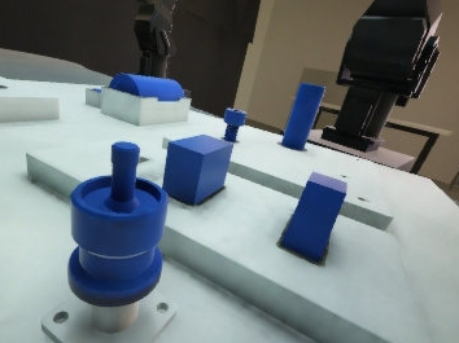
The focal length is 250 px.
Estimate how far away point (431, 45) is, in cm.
25.9
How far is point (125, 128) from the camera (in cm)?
17.1
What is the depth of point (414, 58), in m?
0.261
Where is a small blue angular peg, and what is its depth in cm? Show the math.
Position in the image: (315, 196)
Opposite edges: (299, 253), (332, 177)
Size in pixels = sqrt((332 - 299)^2 + (253 - 177)^2) = 83 px
True size ≈ 2.2 cm
Distance from the camera = focal length * true size / size in pixels = 250 * 2.2 / 83 = 6.6 cm
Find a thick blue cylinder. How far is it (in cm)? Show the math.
Position in the image: (152, 84)
Opposite edges: (110, 82), (183, 93)
Size in pixels = sqrt((183 - 110)^2 + (93 - 82)^2) = 74 px
True size ≈ 6.2 cm
Distance from the camera = focal length * true size / size in pixels = 250 * 6.2 / 74 = 20.9 cm
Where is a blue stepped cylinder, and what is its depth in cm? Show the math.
Position in the image: (127, 237)
Opposite edges: (115, 306), (121, 141)
Size in pixels = sqrt((121 - 115)^2 + (306 - 141)^2) = 165 px
True size ≈ 2.3 cm
Distance from the camera = focal length * true size / size in pixels = 250 * 2.3 / 165 = 3.5 cm
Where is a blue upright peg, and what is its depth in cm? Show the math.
Position in the image: (306, 113)
Opposite edges: (292, 148), (313, 84)
Size in pixels = sqrt((313 - 292)^2 + (148 - 84)^2) = 67 px
True size ≈ 4.1 cm
Distance from the camera = focal length * true size / size in pixels = 250 * 4.1 / 67 = 15.3 cm
